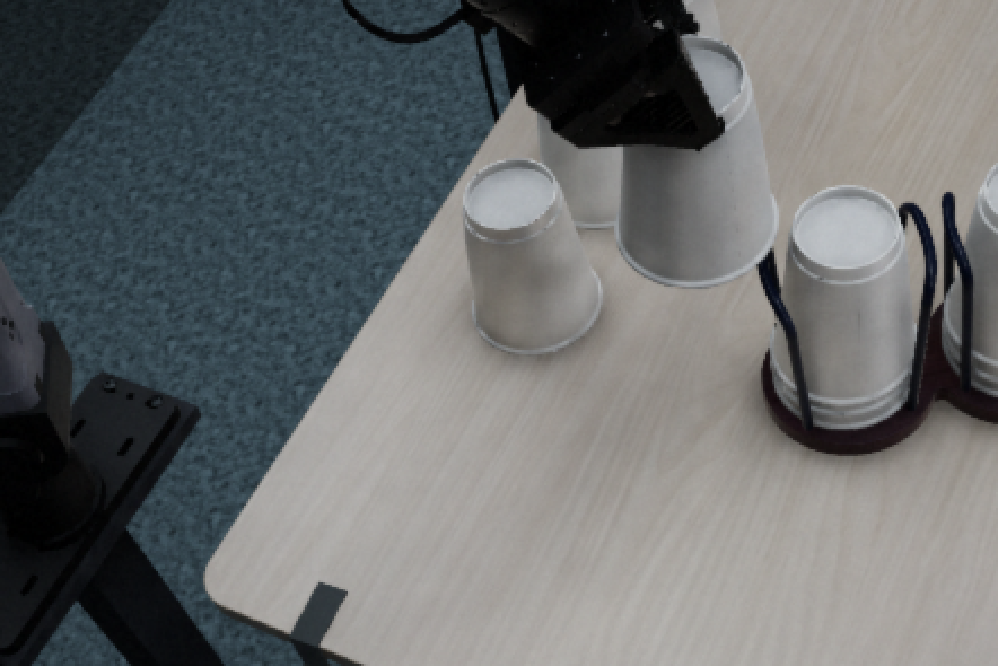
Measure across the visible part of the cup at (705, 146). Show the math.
Physical size ≈ 12.8 cm
Endpoints: (688, 288), (718, 41)
Size in pixels = √((718 − 688)² + (288 − 41)²) = 249 px
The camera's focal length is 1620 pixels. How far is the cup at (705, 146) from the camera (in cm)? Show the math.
Depth = focal length × physical size / size in pixels = 1620 × 12.8 / 249 = 83.3 cm
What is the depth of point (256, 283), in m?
2.002
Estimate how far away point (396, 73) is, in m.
2.151
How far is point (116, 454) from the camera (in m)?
1.050
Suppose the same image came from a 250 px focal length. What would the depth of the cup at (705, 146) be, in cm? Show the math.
Depth = focal length × physical size / size in pixels = 250 × 12.8 / 249 = 12.9 cm
